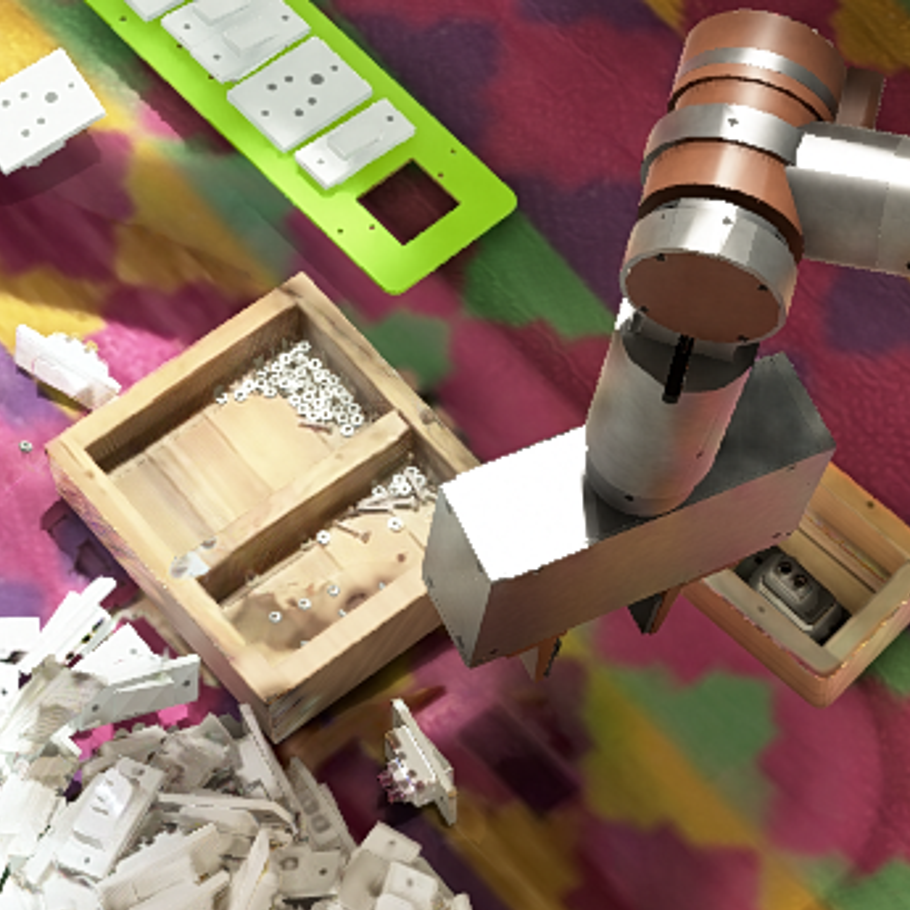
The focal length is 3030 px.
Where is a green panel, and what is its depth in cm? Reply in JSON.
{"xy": [333, 149], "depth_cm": 141.5}
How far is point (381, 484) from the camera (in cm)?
137.2
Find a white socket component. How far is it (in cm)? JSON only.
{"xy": [40, 104], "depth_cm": 143.4}
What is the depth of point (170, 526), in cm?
136.5
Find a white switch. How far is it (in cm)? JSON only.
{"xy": [420, 774], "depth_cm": 129.4}
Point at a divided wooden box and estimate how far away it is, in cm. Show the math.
Position in the image: (320, 447)
Edges: (168, 360), (411, 643)
Size in the image = √((411 − 168)² + (643 − 360)²) = 373 px
True size ≈ 17.1 cm
Depth = focal length × true size ÷ size in the image = 3030 × 17.1 ÷ 373 = 138.9 cm
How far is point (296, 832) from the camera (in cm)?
130.0
